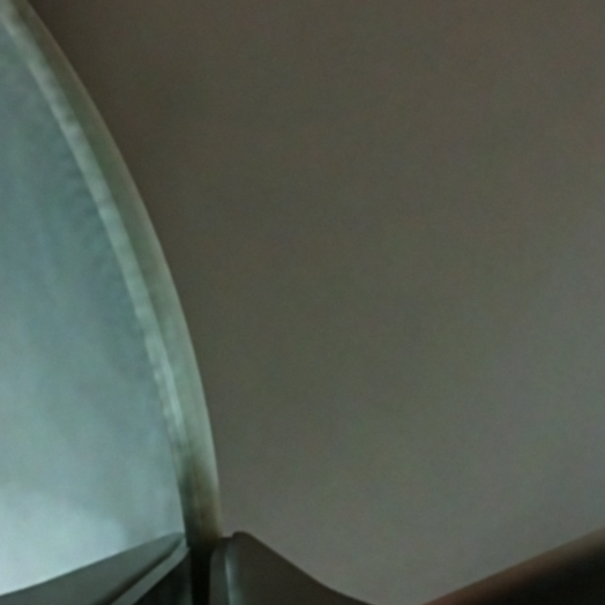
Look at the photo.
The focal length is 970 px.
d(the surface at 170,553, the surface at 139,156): 90 millimeters
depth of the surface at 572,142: 132 millimeters
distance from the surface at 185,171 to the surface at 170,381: 77 millimeters
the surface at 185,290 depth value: 151 millimeters
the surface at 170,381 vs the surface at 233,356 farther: the surface at 233,356
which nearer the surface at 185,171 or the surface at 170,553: the surface at 170,553
